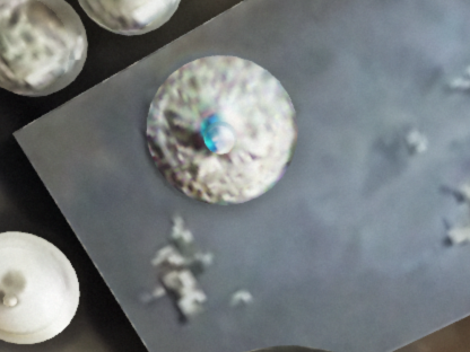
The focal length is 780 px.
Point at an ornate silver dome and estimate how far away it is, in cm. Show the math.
Position in the image: (227, 104)
Opposite edges: (146, 130), (297, 130)
Apparent span = 297 - 146 = 151 px
True span: about 2.8 cm
Distance from the camera = focal length * true span / apparent span = 780 * 2.8 / 151 = 14.5 cm
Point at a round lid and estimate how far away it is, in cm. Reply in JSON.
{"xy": [12, 270], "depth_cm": 17.0}
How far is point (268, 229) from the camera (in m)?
0.154
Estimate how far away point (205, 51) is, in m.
0.144
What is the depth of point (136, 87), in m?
0.146
